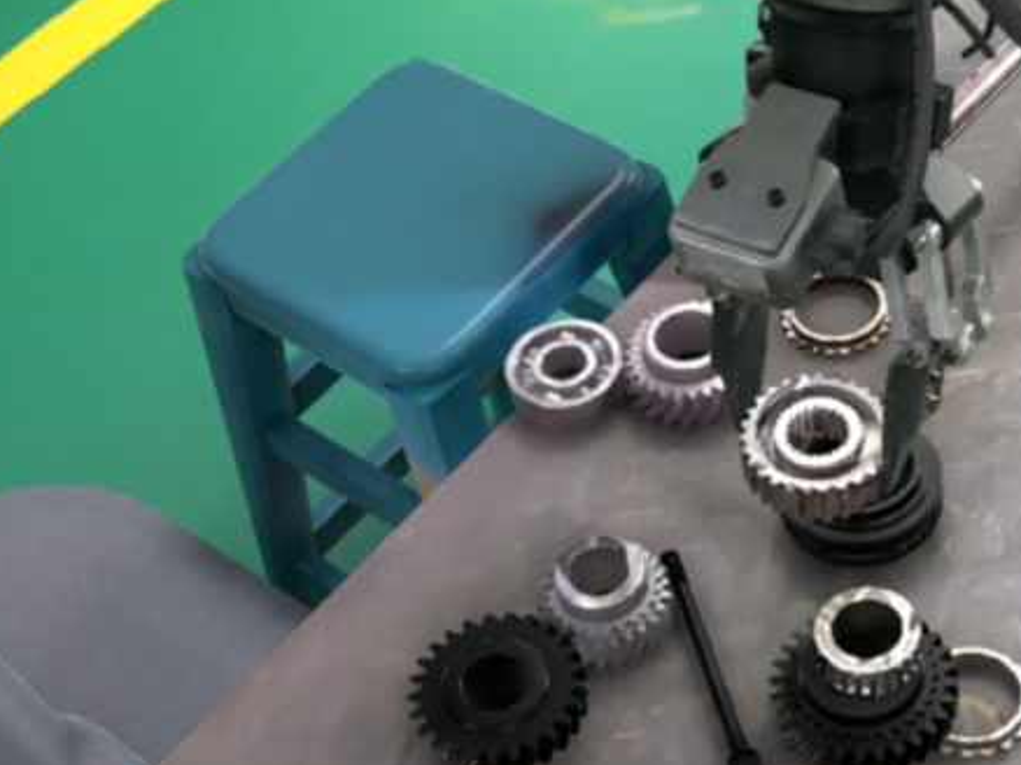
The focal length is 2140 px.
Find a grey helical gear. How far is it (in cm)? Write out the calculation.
Pixel: (653, 348)
Opposite edges: (662, 312), (683, 426)
Span in pixels = sqrt((683 - 662)**2 + (426 - 312)**2) = 116 px
Physical span ~ 5.1 cm
Depth = focal length * physical span / span in pixels = 2140 * 5.1 / 116 = 94.1 cm
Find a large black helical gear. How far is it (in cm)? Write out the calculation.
Pixel: (523, 665)
Opposite edges: (412, 720), (584, 671)
Span in pixels = sqrt((584 - 412)**2 + (720 - 671)**2) = 179 px
Physical span ~ 6.9 cm
Depth = focal length * physical span / span in pixels = 2140 * 6.9 / 179 = 82.5 cm
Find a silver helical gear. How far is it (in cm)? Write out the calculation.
Pixel: (576, 609)
Opposite edges: (564, 550), (653, 645)
Span in pixels = sqrt((653 - 564)**2 + (645 - 550)**2) = 130 px
Physical span ~ 5.2 cm
Depth = focal length * physical span / span in pixels = 2140 * 5.2 / 130 = 85.6 cm
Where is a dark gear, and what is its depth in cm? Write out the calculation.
Pixel: (907, 735)
Opposite edges: (769, 698), (957, 702)
Span in pixels = sqrt((957 - 769)**2 + (702 - 698)**2) = 188 px
Physical span ~ 7.0 cm
Depth = focal length * physical span / span in pixels = 2140 * 7.0 / 188 = 79.7 cm
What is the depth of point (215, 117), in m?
2.233
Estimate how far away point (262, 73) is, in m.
2.266
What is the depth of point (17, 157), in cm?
224.0
